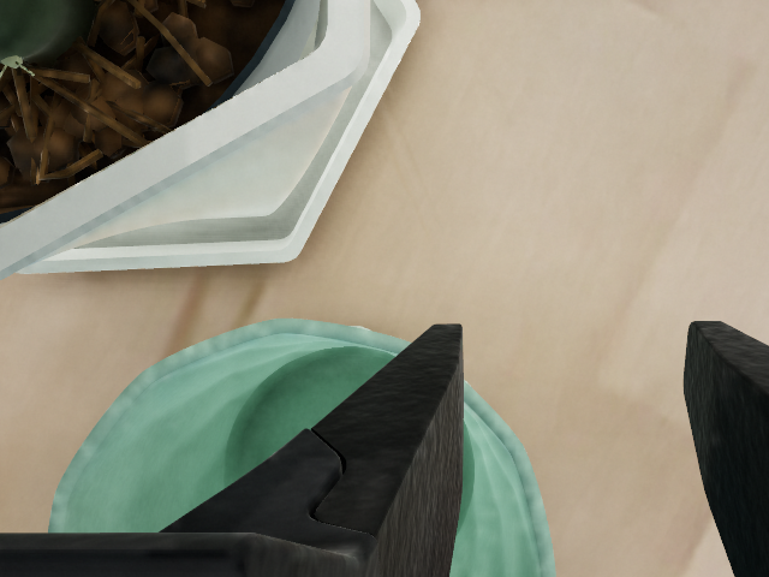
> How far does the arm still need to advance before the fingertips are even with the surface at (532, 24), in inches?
It's 6in.
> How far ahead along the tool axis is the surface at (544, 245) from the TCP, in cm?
14cm.
